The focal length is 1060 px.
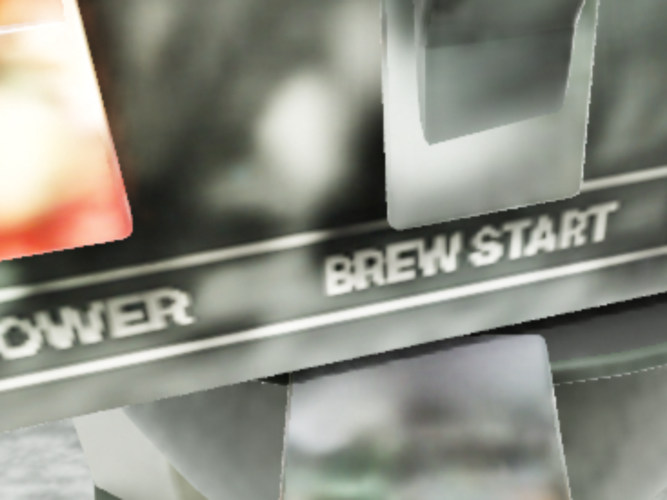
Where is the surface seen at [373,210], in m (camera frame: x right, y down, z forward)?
(0.004, -0.003, 0.093)

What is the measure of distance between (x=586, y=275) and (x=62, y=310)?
1.92 inches

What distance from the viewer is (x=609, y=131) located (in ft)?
0.303

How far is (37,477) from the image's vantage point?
20.93 inches

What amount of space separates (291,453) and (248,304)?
1.5 centimetres

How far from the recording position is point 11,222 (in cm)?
8.1

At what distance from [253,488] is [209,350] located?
0.225 feet

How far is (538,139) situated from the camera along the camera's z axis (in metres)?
0.085

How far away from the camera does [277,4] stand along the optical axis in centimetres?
7.9

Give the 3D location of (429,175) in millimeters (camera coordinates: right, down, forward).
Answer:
(8, -6, 86)

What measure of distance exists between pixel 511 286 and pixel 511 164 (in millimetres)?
19

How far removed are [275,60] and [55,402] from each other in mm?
39

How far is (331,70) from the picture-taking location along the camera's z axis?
0.273 feet

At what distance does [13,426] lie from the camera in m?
0.100

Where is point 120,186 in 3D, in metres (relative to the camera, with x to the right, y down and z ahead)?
(-0.016, -0.005, 0.081)

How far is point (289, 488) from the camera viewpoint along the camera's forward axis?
9.7cm

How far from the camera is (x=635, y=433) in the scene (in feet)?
0.460

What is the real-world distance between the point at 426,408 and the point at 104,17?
0.156 feet
